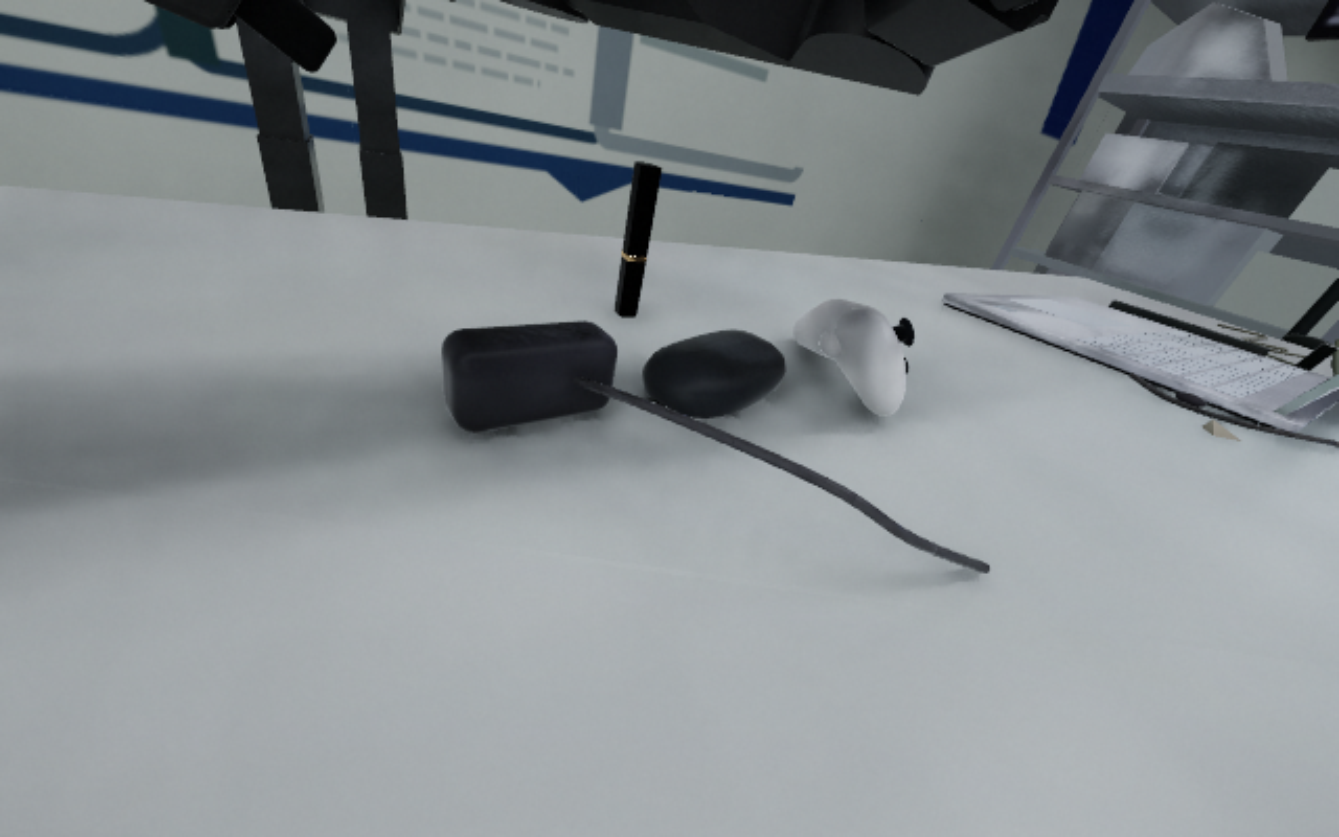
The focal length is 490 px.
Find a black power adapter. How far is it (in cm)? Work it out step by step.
Position in the image: (540, 363)
Opposite edges: (443, 382), (614, 371)
Size in the image = sqrt((614 - 443)^2 + (382 - 371)^2) = 171 px
True size ≈ 7.0 cm
Distance = focal length * true size / size in the image = 490 * 7.0 / 171 = 20.1 cm
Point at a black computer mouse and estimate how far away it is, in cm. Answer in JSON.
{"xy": [716, 373], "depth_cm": 24.4}
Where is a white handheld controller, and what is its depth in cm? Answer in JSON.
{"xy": [852, 335], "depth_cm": 27.4}
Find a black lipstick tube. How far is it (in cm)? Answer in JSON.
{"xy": [641, 204], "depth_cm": 30.6}
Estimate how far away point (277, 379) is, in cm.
20.7
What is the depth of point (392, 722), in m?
0.109
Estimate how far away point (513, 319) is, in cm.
30.8
